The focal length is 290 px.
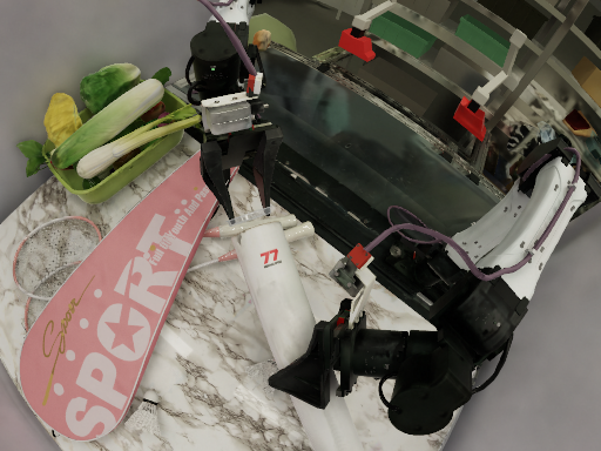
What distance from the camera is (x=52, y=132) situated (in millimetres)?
469

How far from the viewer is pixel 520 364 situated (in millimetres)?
470

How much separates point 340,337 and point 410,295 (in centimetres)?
40.6

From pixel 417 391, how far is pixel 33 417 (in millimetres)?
664

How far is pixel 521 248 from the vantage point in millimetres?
240

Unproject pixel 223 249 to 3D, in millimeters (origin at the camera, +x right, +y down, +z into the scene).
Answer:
(-155, 49, 579)

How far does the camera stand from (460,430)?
1.575 ft

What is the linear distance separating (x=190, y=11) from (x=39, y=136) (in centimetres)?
54.7

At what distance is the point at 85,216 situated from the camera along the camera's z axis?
536 mm

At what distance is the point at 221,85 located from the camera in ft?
1.042

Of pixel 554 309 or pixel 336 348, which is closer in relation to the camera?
pixel 336 348

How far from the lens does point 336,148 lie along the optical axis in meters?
0.789

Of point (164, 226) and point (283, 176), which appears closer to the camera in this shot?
point (164, 226)

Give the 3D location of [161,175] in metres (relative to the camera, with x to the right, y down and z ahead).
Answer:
(-0.327, -0.117, 0.631)

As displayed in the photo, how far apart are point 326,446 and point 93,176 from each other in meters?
0.636

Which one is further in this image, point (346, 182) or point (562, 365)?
point (346, 182)

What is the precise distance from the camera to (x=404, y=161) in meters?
0.831
